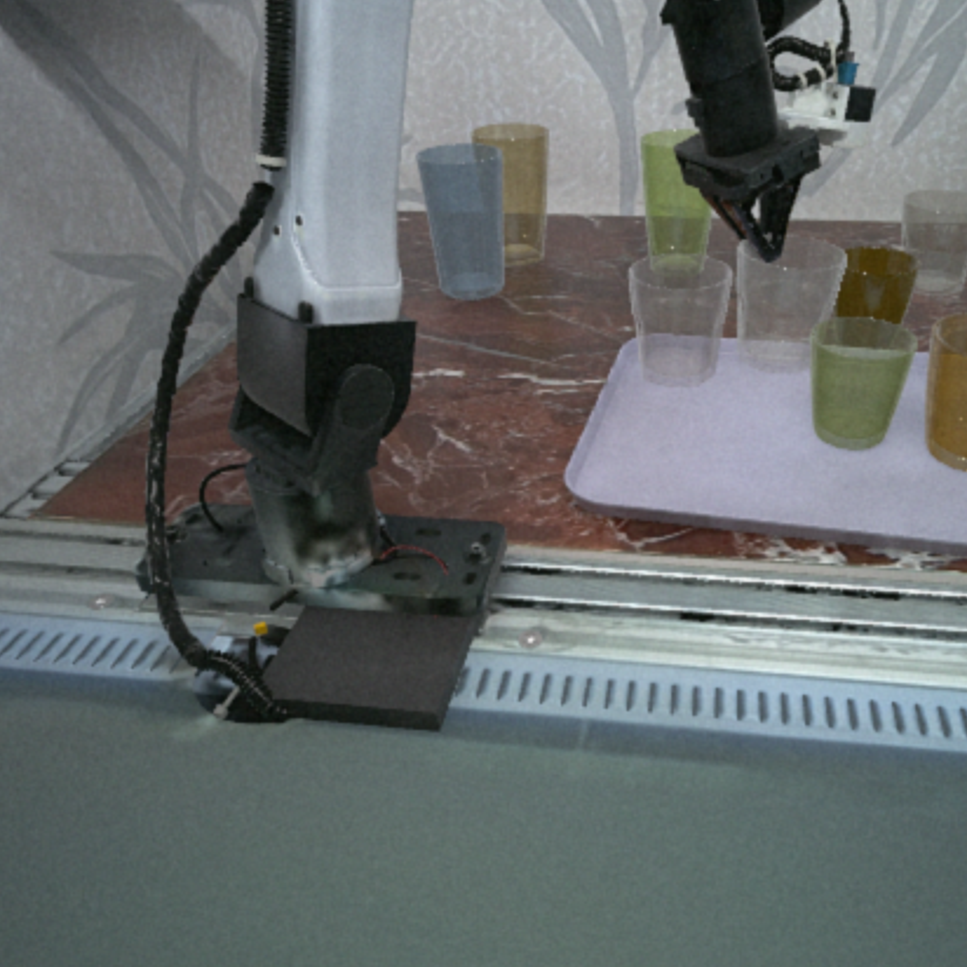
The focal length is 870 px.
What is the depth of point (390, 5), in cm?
39.0
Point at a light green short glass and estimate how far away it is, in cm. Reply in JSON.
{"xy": [843, 386], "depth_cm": 60.4}
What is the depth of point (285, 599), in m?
0.471
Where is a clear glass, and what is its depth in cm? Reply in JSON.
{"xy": [810, 278], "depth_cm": 63.6}
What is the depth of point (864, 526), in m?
0.559
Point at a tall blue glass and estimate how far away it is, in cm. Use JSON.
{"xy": [465, 228], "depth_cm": 85.3}
